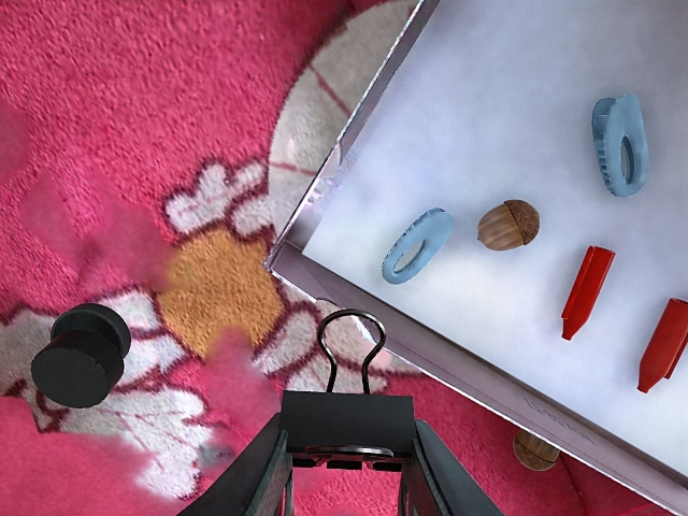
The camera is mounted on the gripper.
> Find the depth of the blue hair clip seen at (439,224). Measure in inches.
6.1 in
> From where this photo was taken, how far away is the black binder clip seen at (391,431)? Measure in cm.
8.7 cm
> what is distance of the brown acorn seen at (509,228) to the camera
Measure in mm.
150 mm
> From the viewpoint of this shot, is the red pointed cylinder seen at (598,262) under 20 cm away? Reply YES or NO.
YES
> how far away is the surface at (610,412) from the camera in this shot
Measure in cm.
18.9 cm
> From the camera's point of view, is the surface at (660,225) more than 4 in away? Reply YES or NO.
YES
